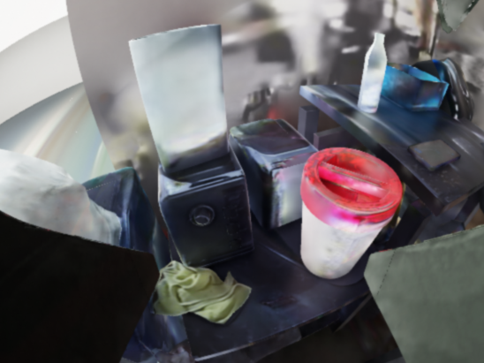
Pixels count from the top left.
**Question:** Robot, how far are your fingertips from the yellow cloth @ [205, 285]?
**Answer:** 394 mm

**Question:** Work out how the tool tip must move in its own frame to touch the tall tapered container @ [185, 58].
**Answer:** 116 mm left, 119 mm up and 286 mm forward

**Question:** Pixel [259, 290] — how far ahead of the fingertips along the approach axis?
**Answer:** 276 mm

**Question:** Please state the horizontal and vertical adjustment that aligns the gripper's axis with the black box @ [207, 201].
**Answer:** 97 mm left and 121 mm down

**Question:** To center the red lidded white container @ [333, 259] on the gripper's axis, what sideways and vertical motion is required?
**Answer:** 126 mm right and 214 mm down

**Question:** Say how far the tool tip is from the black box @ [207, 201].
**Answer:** 338 mm

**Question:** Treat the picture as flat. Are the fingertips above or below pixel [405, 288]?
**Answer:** above

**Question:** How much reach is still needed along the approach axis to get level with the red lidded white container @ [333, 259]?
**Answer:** 255 mm

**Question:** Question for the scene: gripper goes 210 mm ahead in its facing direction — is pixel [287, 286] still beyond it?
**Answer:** yes

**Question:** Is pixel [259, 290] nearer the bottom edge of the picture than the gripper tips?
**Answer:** yes

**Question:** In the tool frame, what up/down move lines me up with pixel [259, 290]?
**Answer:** 312 mm down

